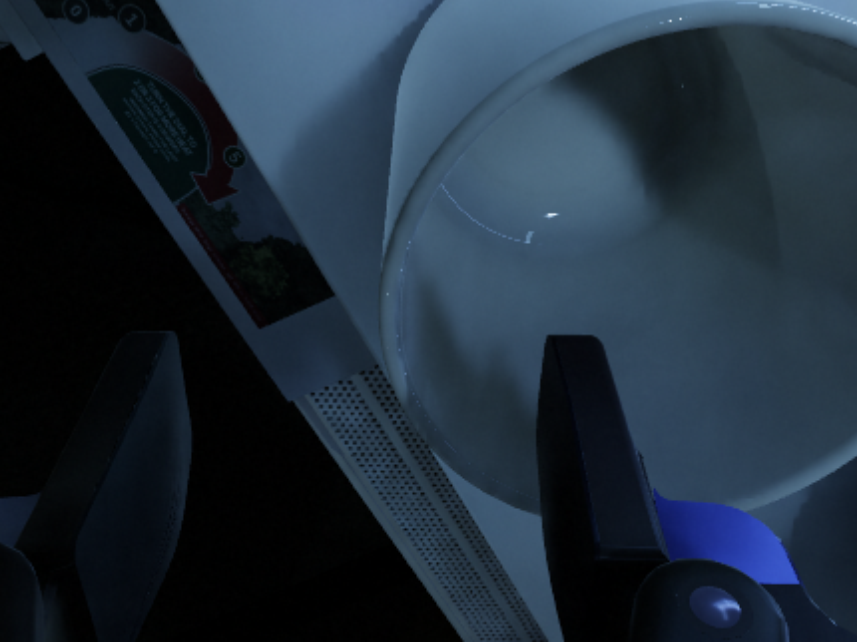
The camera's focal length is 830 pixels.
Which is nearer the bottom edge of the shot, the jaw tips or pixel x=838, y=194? The jaw tips are closer to the bottom edge than pixel x=838, y=194.
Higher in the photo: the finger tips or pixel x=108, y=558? In the photo, the finger tips appear higher than pixel x=108, y=558.
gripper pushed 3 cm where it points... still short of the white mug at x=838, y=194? Yes
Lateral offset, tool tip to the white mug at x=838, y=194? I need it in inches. Should be 3 in right.
